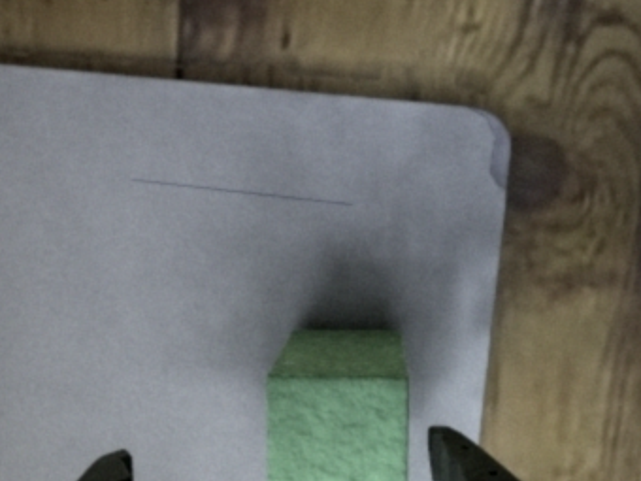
Do you think the point at (44,189) or the green cube at (308,397) is closer to the camera?
=> The green cube at (308,397)
Compute the depth of the point at (78,178) in camera coordinates.
=> About 148 mm
Camera-to-point at (206,402) range?
=> About 153 mm
Find the distance between the point at (385,199) and the camera.
=> About 136 mm
Give me the depth of the point at (591,46).
=> About 132 mm
does the point at (97,338) exceed 300 mm in distance from the camera
=> No
